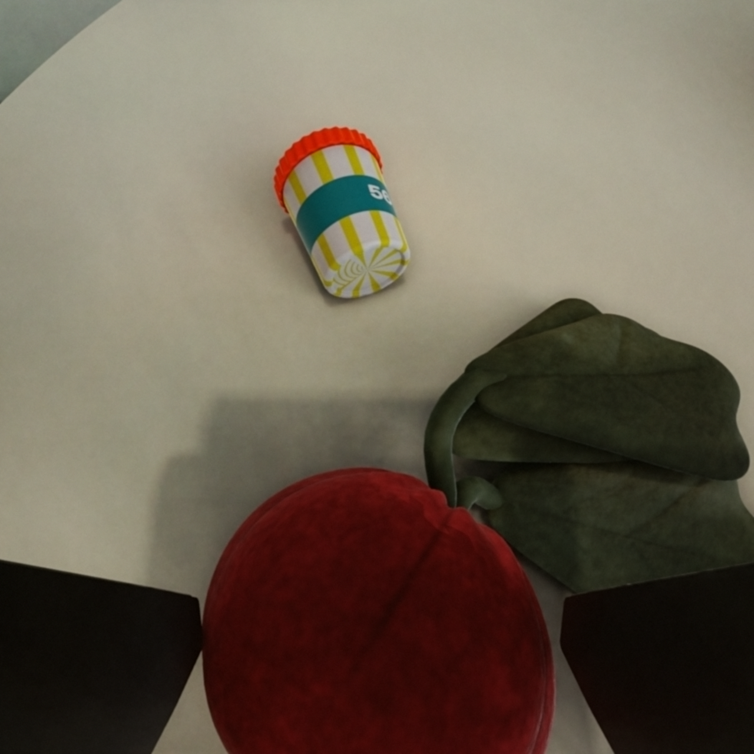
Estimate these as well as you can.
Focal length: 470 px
Operator question: is the striped cup @ (348,237) on the right of the gripper?
no
To aim at the red plush toy @ (642,478), where should the TCP go, across and up or down? Measure in metres.
0.079 right / 0.007 up
How far in front of the end effector tip, along its axis, is the red plush toy @ (642,478)? Measure in metres.
0.050
Would the gripper have to move left or right to meet pixel (688,36)?
right
Where's pixel (739,109) relative to the claw, left or right?
right
You're trying to reach pixel (273,323). Move left or right?
left
